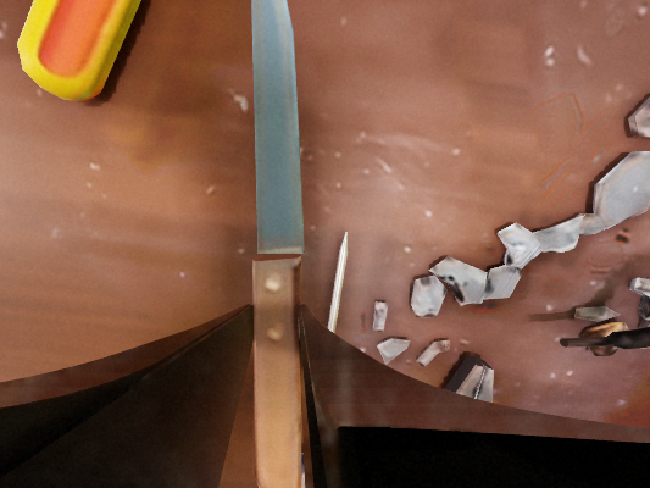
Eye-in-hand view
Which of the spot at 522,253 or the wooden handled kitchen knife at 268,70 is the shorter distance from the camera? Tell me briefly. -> The nearer one is the wooden handled kitchen knife at 268,70.
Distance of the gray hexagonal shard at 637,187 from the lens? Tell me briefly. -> Roughly 148 mm.
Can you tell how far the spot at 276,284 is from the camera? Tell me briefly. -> Around 99 mm.
